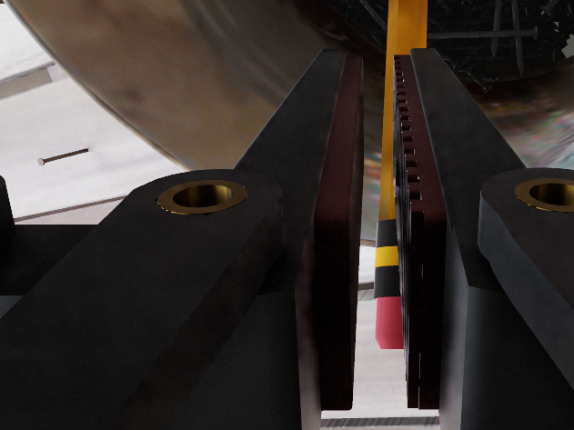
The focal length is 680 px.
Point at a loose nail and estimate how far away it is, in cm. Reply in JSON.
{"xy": [447, 35], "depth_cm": 23.6}
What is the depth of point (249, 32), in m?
0.21
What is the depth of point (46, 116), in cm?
37.4
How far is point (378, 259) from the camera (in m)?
0.12
